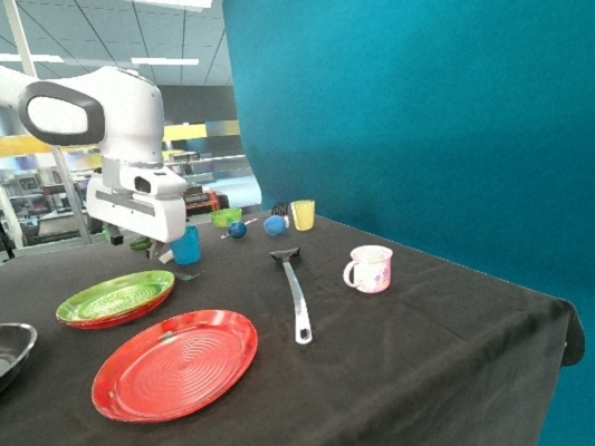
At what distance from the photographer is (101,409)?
1.004ft

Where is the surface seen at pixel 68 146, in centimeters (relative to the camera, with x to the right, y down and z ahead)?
(-33.7, -11.3, 45.1)

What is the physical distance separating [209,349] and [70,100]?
15.39 inches

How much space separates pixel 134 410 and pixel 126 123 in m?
0.380

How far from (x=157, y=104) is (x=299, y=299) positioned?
38.8 cm

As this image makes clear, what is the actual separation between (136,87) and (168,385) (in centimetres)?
41.1

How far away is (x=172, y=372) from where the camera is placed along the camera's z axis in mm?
372

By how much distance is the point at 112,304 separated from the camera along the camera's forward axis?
1.827 feet

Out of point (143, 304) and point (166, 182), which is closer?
point (166, 182)

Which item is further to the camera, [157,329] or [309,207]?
[309,207]

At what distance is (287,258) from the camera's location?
1.977 feet

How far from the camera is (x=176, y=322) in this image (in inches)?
17.96

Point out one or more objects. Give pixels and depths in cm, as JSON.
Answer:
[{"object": "mug", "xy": [377, 274], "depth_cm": 48.1}, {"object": "light blue ball", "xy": [277, 226], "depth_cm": 87.8}, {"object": "empty red plate", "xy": [165, 377], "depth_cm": 36.6}, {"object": "green plate", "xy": [126, 301], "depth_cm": 56.2}, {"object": "spatula", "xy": [282, 255], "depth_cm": 61.0}]

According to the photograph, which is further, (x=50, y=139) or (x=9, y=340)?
(x=9, y=340)

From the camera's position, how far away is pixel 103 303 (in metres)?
0.567

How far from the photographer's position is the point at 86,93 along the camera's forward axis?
43.2cm

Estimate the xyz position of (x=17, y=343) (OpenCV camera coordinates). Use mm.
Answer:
(-413, 180, 457)

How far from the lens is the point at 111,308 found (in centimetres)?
54.4
